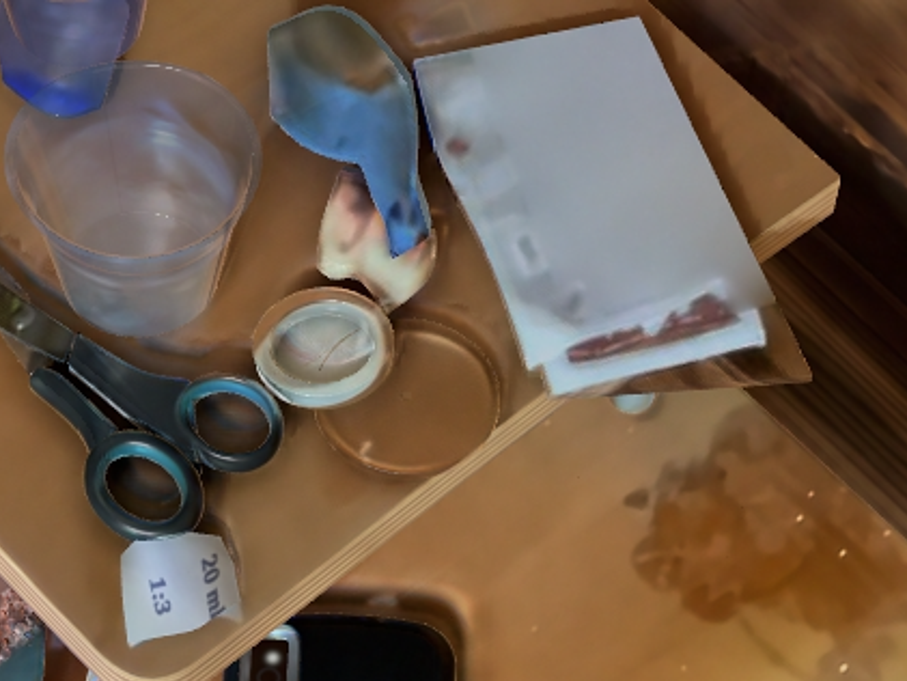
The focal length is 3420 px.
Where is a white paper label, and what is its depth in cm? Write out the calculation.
Location: (160, 600)
Edge pixels: (122, 594), (234, 573)
Apparent size = sqrt((234 - 122)^2 + (594 - 573)^2) = 114 px
Actual size: about 3.5 cm
Depth = focal length * actual size / apparent size = 3420 * 3.5 / 114 = 105.0 cm
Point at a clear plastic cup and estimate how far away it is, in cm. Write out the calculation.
Location: (179, 167)
Edge pixels: (84, 66), (208, 301)
Apparent size = sqrt((208 - 84)^2 + (301 - 66)^2) = 266 px
Actual size: about 8.4 cm
Depth = focal length * actual size / apparent size = 3420 * 8.4 / 266 = 108.0 cm
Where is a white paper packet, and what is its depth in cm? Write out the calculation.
Location: (591, 296)
Edge pixels: (491, 270), (717, 176)
Apparent size = sqrt((717 - 491)^2 + (270 - 176)^2) = 245 px
Actual size: about 8.6 cm
Depth = focal length * actual size / apparent size = 3420 * 8.6 / 245 = 120.0 cm
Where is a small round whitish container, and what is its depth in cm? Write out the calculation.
Location: (302, 330)
Edge pixels: (252, 348), (393, 348)
Apparent size = 393 - 252 = 141 px
Actual size: about 4.5 cm
Depth = focal length * actual size / apparent size = 3420 * 4.5 / 141 = 109.1 cm
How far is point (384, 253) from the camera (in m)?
1.117
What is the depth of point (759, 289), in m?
1.135
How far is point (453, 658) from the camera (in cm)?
122.6
